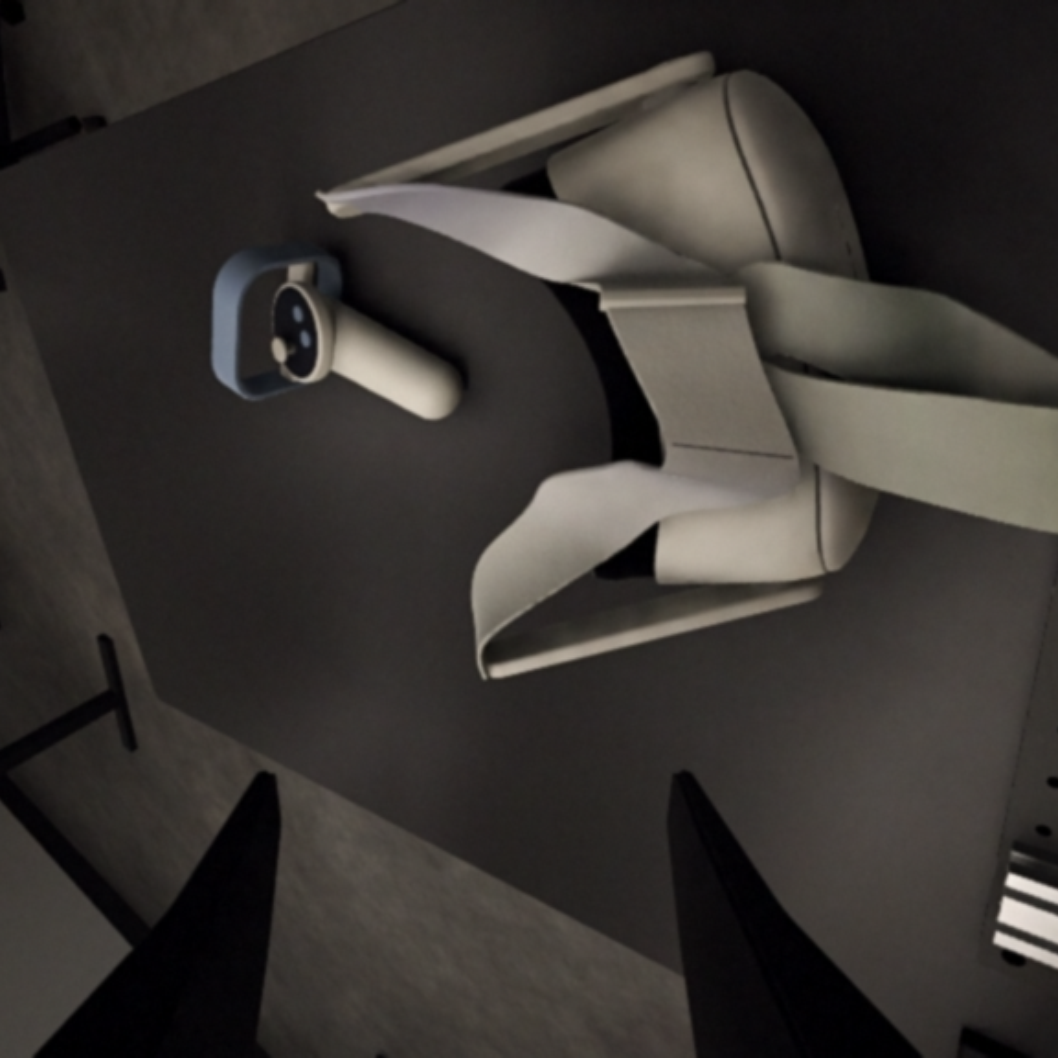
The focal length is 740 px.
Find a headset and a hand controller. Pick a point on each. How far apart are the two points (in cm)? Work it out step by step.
Headset: pixel (834, 393), depth ≈ 22.0 cm
Hand controller: pixel (300, 311), depth ≈ 40.9 cm
Offset across the image ≈ 21.6 cm
Depth offset = 40.9 − 22.0 = 18.9 cm
Total distance = √(offset across the image² + depth offset²) = √(21.6² + 18.9²) = 28.7 cm
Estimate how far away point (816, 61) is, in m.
0.263
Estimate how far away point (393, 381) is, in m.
0.401
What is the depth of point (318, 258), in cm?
41.4
